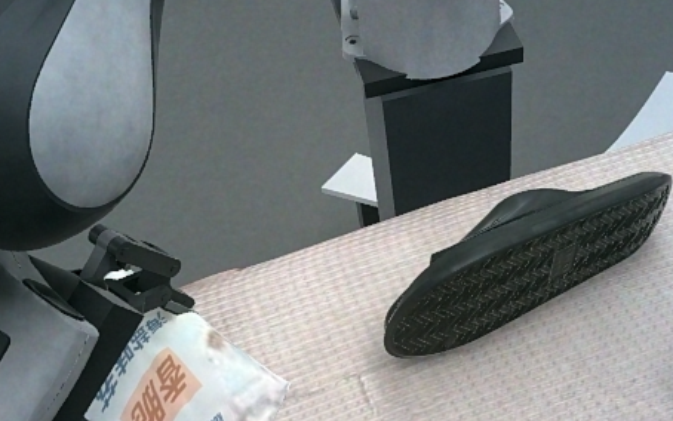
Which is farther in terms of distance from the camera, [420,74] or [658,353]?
[420,74]

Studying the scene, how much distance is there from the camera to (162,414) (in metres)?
0.578

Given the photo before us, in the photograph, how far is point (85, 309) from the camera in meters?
0.460

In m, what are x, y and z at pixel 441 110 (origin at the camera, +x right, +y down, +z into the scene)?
(0.111, -0.106, 1.040)

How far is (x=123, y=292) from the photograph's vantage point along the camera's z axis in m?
0.575

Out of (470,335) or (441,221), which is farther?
(441,221)

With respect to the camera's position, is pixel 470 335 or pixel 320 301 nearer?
pixel 470 335

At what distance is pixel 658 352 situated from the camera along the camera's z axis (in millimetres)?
770

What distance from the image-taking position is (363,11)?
0.992 meters

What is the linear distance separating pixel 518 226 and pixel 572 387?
0.136 metres

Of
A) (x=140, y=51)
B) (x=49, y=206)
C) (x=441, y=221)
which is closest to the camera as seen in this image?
(x=49, y=206)

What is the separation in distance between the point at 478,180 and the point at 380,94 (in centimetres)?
18.3

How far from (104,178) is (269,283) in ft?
1.681

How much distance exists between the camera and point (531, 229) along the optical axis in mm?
736

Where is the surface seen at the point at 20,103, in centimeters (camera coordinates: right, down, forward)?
(-10.6, -3.6, 33.0)

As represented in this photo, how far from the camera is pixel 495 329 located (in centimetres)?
80.0

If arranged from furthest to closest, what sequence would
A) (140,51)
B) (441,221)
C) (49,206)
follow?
(441,221) → (140,51) → (49,206)

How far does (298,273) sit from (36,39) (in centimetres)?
55.2

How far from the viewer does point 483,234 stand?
73.5cm

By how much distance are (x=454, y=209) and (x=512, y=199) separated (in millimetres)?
119

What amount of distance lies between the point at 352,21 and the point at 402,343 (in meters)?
0.441

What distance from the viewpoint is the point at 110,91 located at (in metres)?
0.354

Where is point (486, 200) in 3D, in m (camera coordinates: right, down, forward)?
(0.139, -0.009, 0.900)
